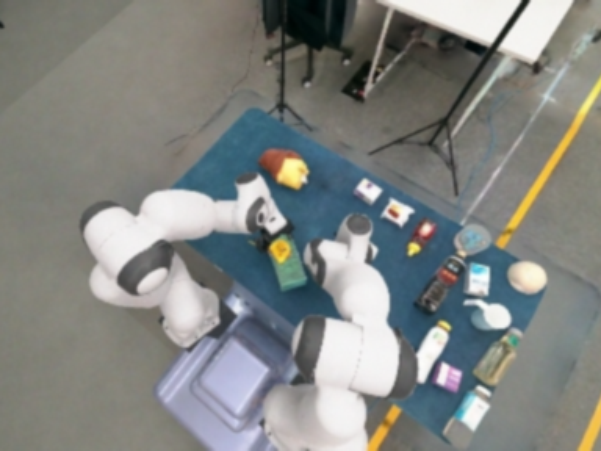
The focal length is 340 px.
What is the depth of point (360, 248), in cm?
92.6
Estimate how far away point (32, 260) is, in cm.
220.4
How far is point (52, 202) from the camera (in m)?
2.35
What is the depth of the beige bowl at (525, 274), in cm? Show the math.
Physical size ≈ 10.7 cm
Edges: (515, 287), (538, 265)
Size in pixels = sqrt((538 - 515)^2 + (287 - 265)^2) = 32 px
Distance = focal length * physical size / size in pixels = 340 * 10.7 / 32 = 113.7 cm
